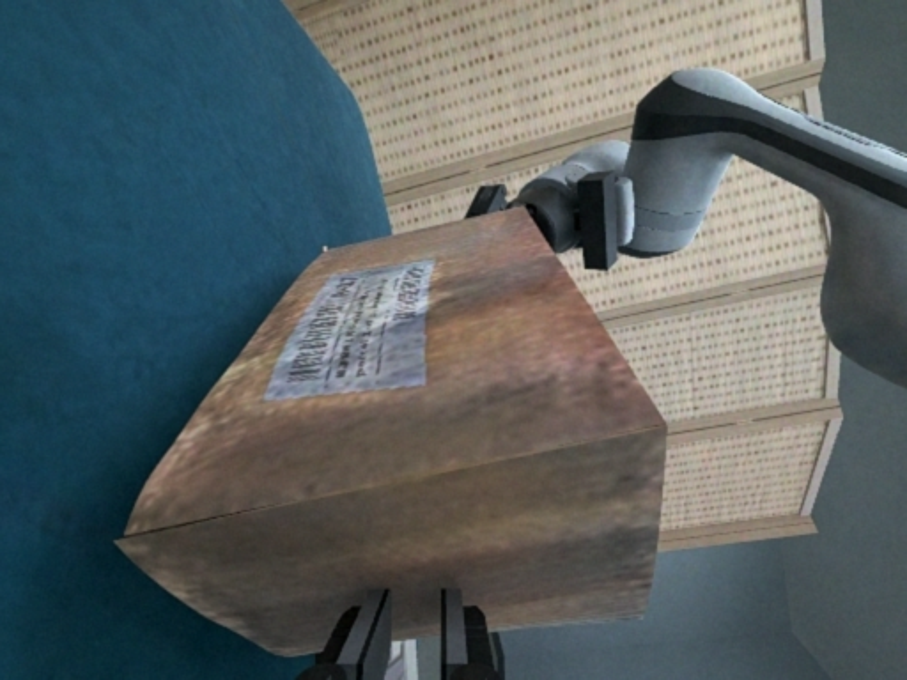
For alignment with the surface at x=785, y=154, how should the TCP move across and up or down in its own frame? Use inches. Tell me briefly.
Go 10.9 in to the right and 10.2 in up.
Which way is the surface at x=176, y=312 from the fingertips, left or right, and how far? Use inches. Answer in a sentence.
For the fingers to line up with the surface at x=176, y=312, the hand should shift 5.1 in to the left.
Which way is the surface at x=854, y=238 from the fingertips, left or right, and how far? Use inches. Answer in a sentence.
For the fingers to line up with the surface at x=854, y=238, the hand should shift 12.3 in to the right.
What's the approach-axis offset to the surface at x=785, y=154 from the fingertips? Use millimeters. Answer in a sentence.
The approach depth from the fingertips to the surface at x=785, y=154 is about 153 mm.
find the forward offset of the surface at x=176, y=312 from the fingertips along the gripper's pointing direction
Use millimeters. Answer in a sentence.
The forward distance from the fingertips along the tool axis to the surface at x=176, y=312 is 61 mm.
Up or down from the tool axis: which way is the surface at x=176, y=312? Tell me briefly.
It's up.
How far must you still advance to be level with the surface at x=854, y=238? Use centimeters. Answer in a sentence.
The gripper's remaining advance to be level with the surface at x=854, y=238 is 14.3 cm.
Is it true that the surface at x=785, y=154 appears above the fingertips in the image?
Yes.
